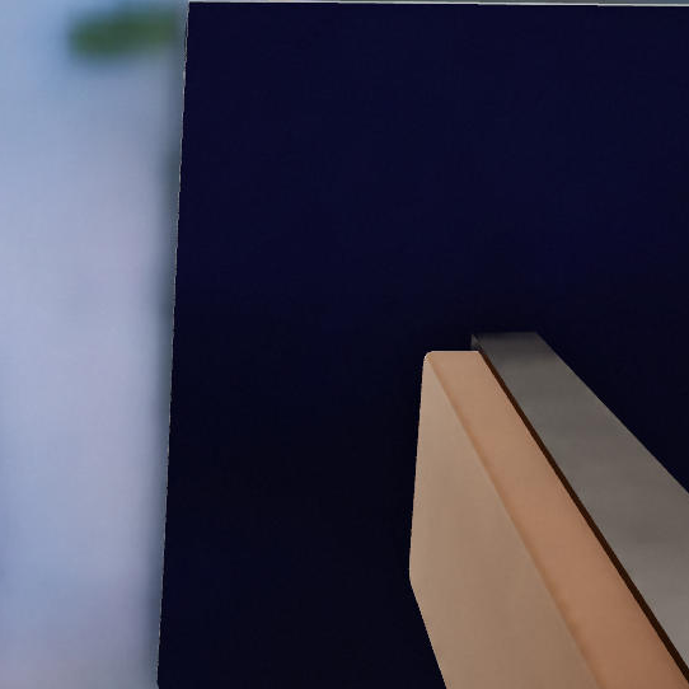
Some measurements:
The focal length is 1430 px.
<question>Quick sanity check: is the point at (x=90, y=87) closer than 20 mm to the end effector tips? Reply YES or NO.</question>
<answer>NO.</answer>
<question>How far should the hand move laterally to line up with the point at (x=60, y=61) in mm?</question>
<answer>9 mm to the left.</answer>
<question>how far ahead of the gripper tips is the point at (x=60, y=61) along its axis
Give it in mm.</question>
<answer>24 mm.</answer>
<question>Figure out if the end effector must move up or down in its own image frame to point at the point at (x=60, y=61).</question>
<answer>Up.</answer>
